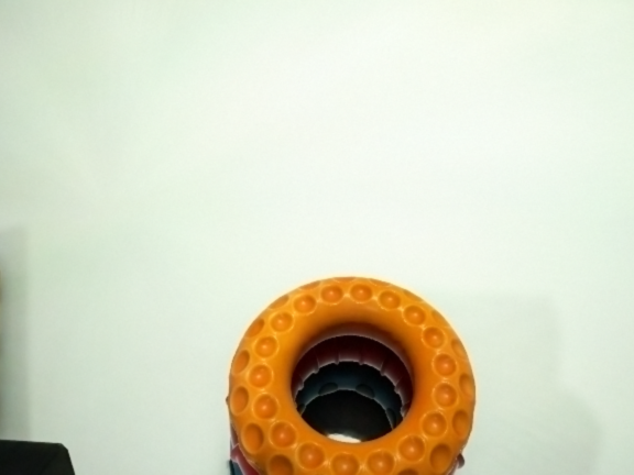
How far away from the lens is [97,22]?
46.5 cm

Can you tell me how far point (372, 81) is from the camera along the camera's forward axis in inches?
16.77

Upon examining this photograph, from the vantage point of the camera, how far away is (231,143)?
1.271 feet

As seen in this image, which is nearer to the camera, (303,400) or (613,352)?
(303,400)

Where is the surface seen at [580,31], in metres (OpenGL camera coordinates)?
(0.211, 0.166, -0.467)

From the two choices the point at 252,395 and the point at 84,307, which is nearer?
the point at 252,395

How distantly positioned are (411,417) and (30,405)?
18.4 cm

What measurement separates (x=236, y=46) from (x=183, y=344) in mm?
245

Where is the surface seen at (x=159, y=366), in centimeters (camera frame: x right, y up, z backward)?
(-7.6, -6.3, -29.4)

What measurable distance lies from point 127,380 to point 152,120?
183 mm

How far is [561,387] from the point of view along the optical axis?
286mm

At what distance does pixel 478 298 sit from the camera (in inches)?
12.48

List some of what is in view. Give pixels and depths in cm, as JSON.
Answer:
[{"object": "orange ring", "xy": [345, 310], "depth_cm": 22.5}]

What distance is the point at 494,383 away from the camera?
28.8 centimetres

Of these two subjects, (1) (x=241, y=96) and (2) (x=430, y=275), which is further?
(1) (x=241, y=96)

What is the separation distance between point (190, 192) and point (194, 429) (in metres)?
0.144

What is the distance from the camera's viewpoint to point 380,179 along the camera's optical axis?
0.369m

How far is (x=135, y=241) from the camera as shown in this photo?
1.115ft
